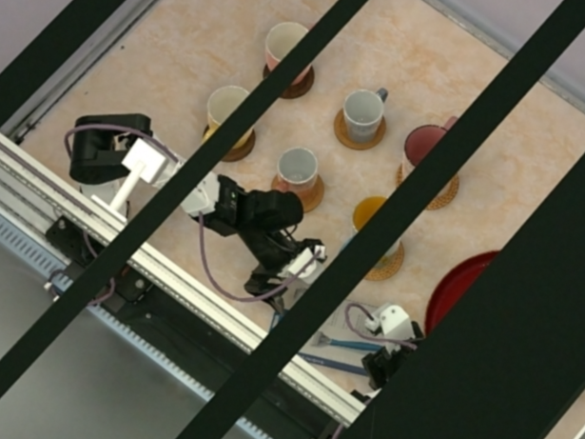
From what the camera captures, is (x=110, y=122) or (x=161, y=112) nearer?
(x=110, y=122)

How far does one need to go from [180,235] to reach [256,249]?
23.4 centimetres

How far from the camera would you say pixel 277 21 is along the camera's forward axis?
14.961ft

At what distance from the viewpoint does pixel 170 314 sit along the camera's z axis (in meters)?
4.305

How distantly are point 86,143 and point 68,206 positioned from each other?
2.077ft

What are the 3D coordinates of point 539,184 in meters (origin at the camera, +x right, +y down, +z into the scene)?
(0.427, -0.061, 4.422)

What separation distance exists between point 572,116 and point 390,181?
1.133ft

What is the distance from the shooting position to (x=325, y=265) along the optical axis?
14.267ft

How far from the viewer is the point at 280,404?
13.899 ft

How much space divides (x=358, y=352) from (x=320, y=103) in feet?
1.619

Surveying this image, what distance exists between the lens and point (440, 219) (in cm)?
439.0

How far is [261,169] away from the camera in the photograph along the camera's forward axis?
4428 mm

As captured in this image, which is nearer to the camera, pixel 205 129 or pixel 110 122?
pixel 110 122

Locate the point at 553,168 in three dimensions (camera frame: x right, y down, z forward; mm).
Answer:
(451, -89, 4437)

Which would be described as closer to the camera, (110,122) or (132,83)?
(110,122)

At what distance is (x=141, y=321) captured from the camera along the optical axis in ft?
14.100

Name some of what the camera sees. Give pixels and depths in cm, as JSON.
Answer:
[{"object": "blue-grey cup", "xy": [363, 126], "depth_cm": 436.5}, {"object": "small pink cup", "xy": [294, 170], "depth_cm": 439.8}]

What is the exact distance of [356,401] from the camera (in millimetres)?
3228
